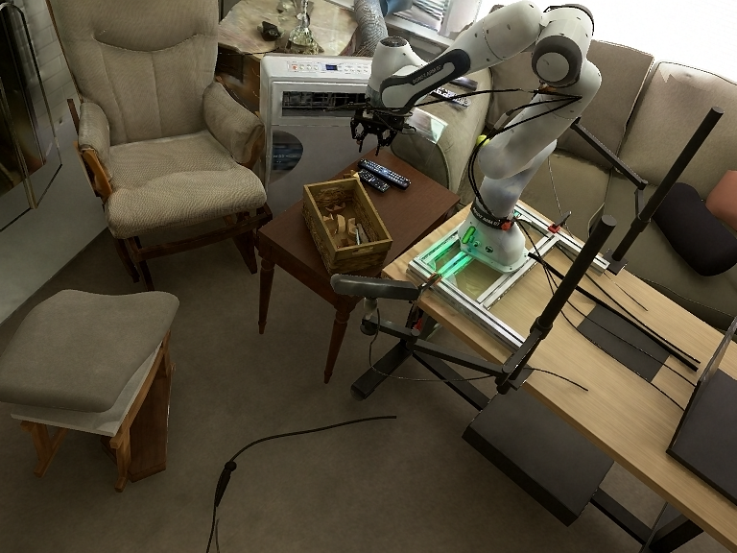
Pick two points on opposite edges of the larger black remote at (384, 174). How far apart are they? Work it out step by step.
True span ~ 21.1 cm
Edge pixels: (357, 161), (408, 186)
Span in the image = sqrt((408 - 357)**2 + (186 - 161)**2) = 57 px
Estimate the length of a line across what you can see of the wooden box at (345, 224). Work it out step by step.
True span ~ 32.4 cm
Edge pixels: (326, 181), (366, 269)
Span in the image = sqrt((366 - 326)**2 + (269 - 181)**2) = 97 px
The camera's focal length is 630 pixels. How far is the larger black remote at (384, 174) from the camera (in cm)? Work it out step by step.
Depth = focal length * true span / span in the image = 630 * 21.1 / 57 = 233.2 cm
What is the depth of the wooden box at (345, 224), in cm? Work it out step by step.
Depth = focal length * true span / span in the image = 630 * 32.4 / 97 = 210.4 cm
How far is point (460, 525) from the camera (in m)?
2.10
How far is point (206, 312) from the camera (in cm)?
249.2
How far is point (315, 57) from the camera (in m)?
2.37
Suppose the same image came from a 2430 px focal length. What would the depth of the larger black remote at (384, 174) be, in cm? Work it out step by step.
Depth = focal length * true span / span in the image = 2430 * 21.1 / 57 = 899.5 cm
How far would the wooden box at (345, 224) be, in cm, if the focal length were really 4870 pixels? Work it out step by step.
Depth = focal length * true span / span in the image = 4870 * 32.4 / 97 = 1626.7 cm
